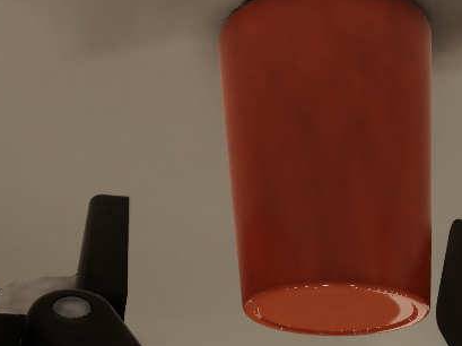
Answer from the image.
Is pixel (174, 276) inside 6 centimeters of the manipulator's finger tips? no
